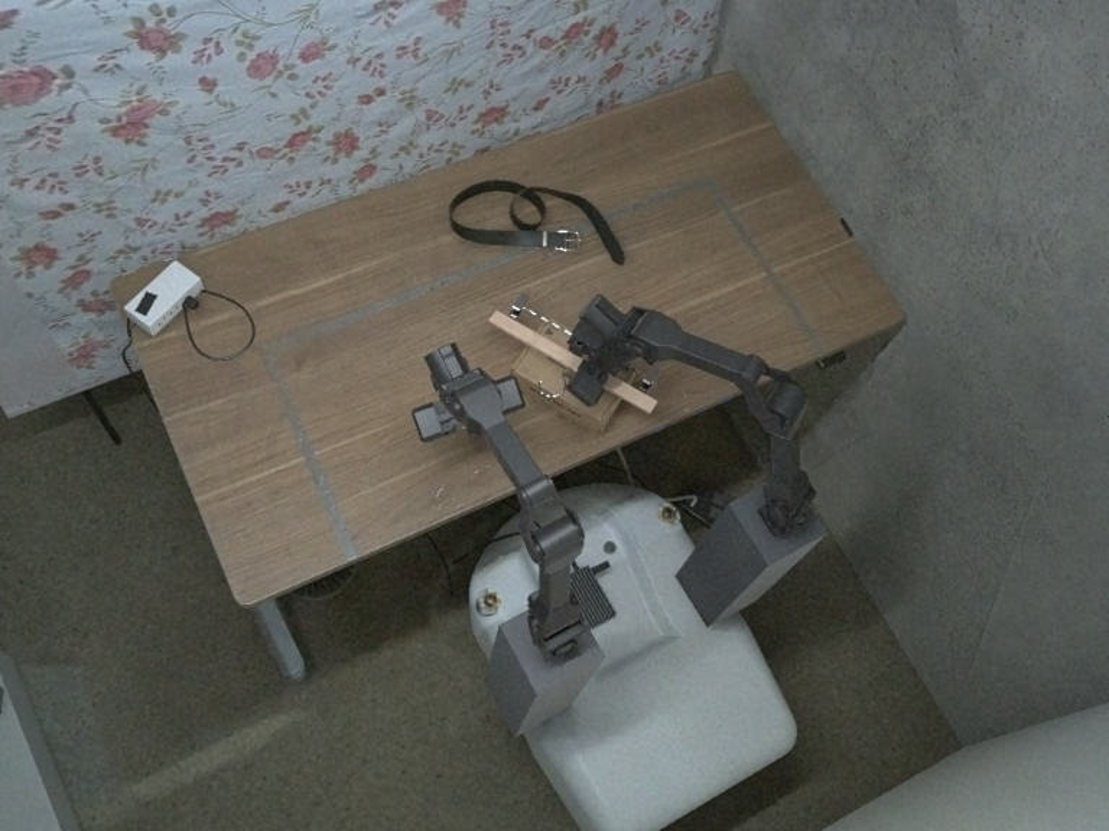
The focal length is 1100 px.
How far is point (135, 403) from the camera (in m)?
2.961
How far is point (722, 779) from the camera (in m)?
2.377
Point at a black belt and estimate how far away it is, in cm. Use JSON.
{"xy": [612, 247], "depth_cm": 229.9}
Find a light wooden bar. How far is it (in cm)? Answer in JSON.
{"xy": [511, 326], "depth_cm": 208.8}
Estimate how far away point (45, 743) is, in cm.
257.2
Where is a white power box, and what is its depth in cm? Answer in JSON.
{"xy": [174, 280], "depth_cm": 212.1}
